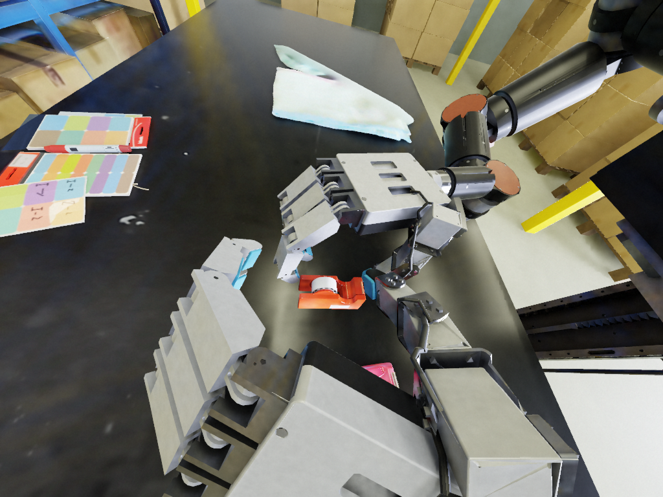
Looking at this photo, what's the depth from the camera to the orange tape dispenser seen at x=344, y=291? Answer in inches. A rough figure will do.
12 inches
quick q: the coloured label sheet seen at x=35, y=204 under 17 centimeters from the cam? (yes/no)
no
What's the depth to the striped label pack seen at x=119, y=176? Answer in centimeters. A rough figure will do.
44 centimeters
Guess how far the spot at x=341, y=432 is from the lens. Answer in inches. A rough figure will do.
3 inches
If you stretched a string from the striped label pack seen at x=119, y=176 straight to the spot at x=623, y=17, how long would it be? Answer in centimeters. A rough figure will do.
100 centimeters
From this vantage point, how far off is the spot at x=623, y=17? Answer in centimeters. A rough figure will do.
34 centimeters
